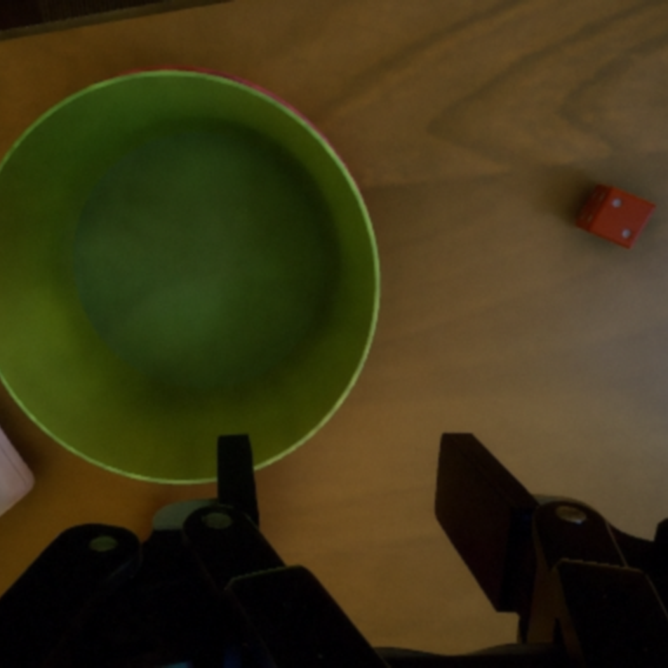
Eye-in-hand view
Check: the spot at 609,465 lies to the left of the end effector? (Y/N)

N

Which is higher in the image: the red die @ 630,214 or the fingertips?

The red die @ 630,214

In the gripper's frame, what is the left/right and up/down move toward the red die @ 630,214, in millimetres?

Right: 100 mm, up: 52 mm

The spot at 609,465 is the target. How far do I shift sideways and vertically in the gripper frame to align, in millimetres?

Right: 114 mm, down: 38 mm

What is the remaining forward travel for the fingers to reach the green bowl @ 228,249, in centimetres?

9 cm

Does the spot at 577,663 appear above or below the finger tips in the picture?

Below

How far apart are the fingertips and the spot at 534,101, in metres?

0.14 m

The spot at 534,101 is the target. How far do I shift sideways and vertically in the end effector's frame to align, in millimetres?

Right: 76 mm, up: 86 mm

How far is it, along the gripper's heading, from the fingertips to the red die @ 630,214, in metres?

0.07 m

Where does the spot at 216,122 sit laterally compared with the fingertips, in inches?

Left: 1 in

